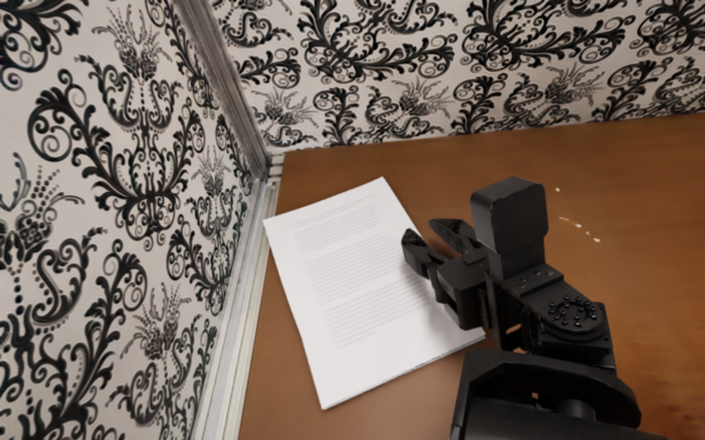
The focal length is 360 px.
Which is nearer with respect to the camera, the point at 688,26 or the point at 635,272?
the point at 635,272

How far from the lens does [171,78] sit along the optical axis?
46.3 centimetres

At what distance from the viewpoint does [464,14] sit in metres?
0.495

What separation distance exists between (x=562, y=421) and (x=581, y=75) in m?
0.549

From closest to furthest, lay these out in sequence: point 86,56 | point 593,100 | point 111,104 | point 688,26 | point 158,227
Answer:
point 86,56
point 111,104
point 158,227
point 688,26
point 593,100

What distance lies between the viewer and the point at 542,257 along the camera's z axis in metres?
0.288

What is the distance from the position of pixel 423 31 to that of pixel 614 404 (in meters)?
0.486

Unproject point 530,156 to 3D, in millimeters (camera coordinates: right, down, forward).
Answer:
(302, -108, 615)

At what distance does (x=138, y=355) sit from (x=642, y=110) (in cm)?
83.1

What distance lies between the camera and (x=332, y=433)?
396 mm

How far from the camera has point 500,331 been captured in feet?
1.077

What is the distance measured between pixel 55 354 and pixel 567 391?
0.378m

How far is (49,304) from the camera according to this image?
0.282 meters

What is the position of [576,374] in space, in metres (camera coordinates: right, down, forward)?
(0.142, 0.098, 0.230)

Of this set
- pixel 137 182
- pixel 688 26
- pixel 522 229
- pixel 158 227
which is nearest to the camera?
pixel 522 229

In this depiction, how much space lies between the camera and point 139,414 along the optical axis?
36.9 cm

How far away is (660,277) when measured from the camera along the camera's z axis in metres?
0.459

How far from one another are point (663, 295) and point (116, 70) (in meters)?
0.672

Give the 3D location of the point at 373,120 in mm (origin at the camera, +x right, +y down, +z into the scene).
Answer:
(38, -179, 652)

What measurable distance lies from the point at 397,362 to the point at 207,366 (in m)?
0.270

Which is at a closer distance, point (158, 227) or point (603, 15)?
point (158, 227)

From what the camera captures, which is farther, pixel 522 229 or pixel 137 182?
pixel 137 182

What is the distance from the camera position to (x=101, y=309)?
1.086 ft
